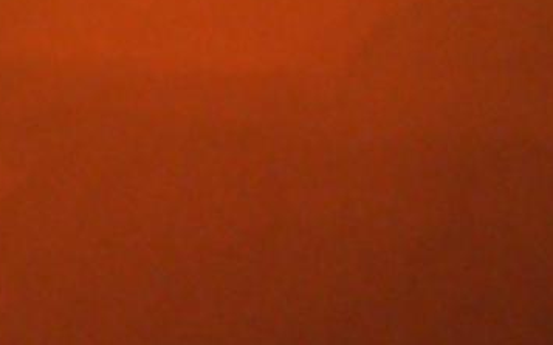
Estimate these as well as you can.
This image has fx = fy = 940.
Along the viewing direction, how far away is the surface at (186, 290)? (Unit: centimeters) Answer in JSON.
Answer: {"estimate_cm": 3}
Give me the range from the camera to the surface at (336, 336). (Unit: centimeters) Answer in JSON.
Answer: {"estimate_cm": 3}
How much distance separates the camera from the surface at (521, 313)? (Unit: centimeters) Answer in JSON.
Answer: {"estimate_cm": 3}
